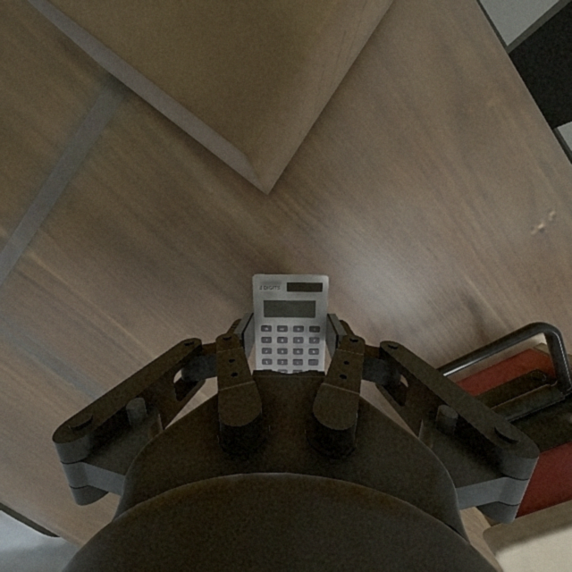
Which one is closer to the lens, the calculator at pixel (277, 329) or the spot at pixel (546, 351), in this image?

The calculator at pixel (277, 329) is in front.

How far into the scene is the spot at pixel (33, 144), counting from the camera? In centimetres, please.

16.6 centimetres or so.

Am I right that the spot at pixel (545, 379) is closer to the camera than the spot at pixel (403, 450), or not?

No.

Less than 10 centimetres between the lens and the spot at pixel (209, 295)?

No.

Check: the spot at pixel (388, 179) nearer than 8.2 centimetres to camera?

No.

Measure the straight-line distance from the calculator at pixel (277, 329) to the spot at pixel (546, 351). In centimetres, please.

Estimated: 24.1 centimetres.

